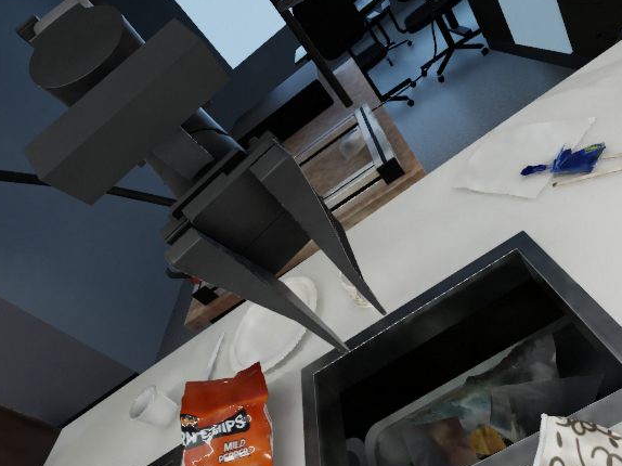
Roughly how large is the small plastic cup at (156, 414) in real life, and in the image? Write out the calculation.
Actual size ≈ 5.9 cm
Edge pixels: (136, 398), (167, 424)
Size in the image = √((167 − 136)² + (424 − 398)²) = 40 px
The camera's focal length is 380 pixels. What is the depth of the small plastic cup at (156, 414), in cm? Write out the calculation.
Depth = focal length × actual size ÷ size in the image = 380 × 5.9 ÷ 40 = 56.0 cm
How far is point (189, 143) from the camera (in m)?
0.22
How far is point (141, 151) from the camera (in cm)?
18.2
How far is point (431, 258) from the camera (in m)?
0.44
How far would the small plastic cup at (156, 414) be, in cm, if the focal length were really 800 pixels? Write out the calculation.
Depth = focal length × actual size ÷ size in the image = 800 × 5.9 ÷ 40 = 118.0 cm
